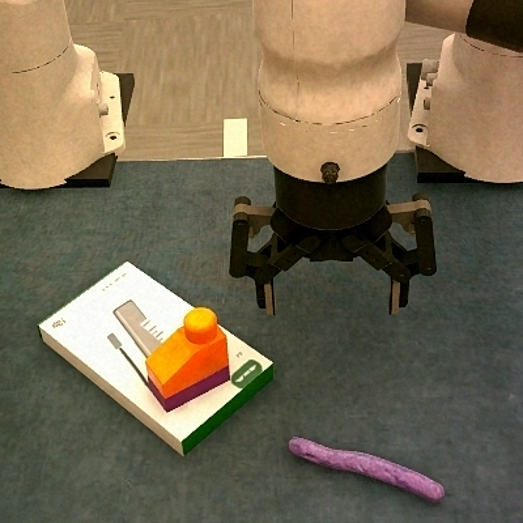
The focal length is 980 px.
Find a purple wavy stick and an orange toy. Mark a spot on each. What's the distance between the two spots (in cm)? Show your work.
Purple wavy stick: at (323, 453), depth ≈ 79.1 cm
Orange toy: at (182, 364), depth ≈ 79.9 cm
Difference in the image plane ≈ 13.4 cm
Depth difference = 79.9 − 79.1 = 0.8 cm
Total distance = √(difference in the image plane² + depth difference²) = √(13.4² + 0.8²) = 13.4 cm
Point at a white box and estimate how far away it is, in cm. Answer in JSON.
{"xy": [123, 301], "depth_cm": 92.4}
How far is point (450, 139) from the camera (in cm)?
101.5
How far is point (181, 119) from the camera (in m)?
2.409
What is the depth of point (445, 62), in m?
1.012
